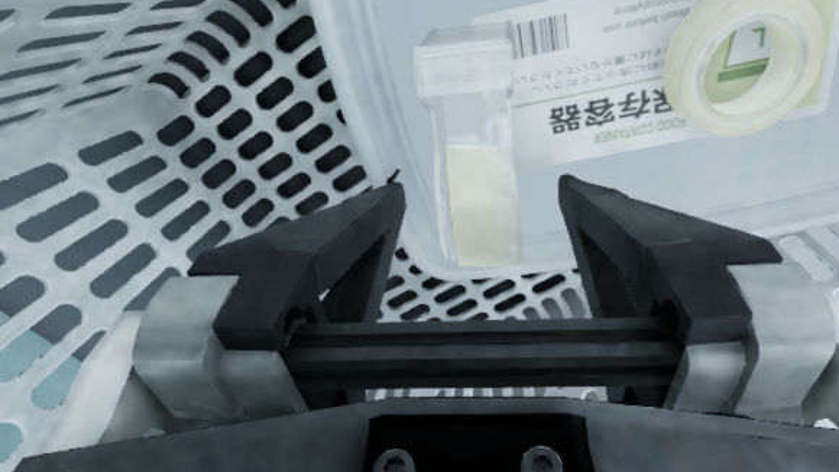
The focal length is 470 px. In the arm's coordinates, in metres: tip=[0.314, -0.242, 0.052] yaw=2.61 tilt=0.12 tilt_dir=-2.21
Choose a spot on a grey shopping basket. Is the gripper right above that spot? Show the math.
Grey shopping basket: at (16, 146)
Going straight down, the gripper lands at: (480, 189)
Offset right in the picture ≈ -0.175 m
Offset up in the picture ≈ 0.017 m
Picture right, in the arm's axes = (cos(yaw), sin(yaw)) = (cos(2.61), sin(2.61)) = (-0.862, 0.507)
Picture up, in the arm's axes = (-sin(yaw), cos(yaw)) = (-0.507, -0.862)
Move = offset right · picture right + offset up · picture up = -0.175 · (-0.862, 0.507) + 0.017 · (-0.507, -0.862) = (0.142, -0.103) m
Goal = tip + move = (0.314, -0.242) + (0.142, -0.103) = (0.456, -0.345) m
Length of the move = √(0.142² + (-0.103)²) = 0.175 m
Lined up (within 0.02 m)? 0.175 ≥ 0.02, so no
